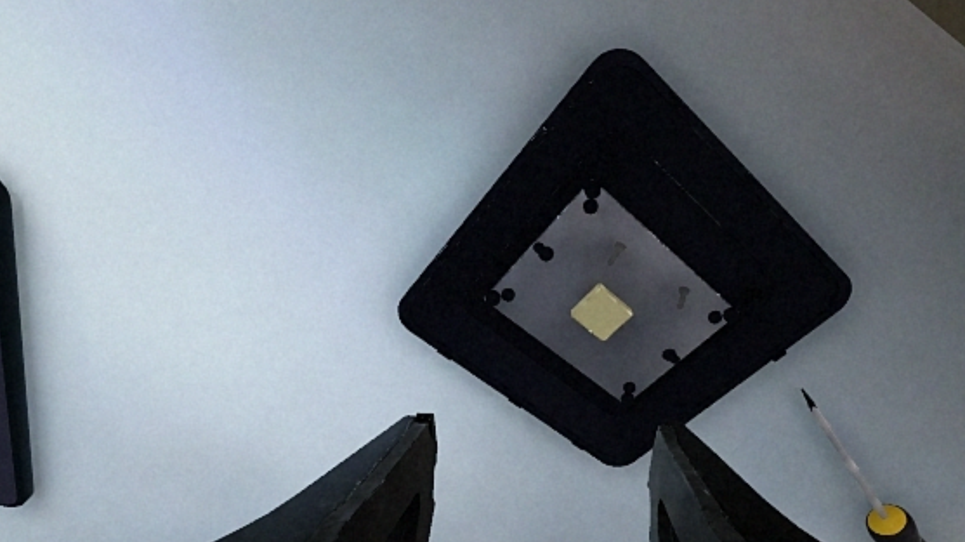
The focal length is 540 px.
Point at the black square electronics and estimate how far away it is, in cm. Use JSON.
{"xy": [646, 150], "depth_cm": 15.2}
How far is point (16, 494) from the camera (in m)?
0.237
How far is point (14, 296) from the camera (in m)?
0.186
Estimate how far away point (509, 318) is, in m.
0.186
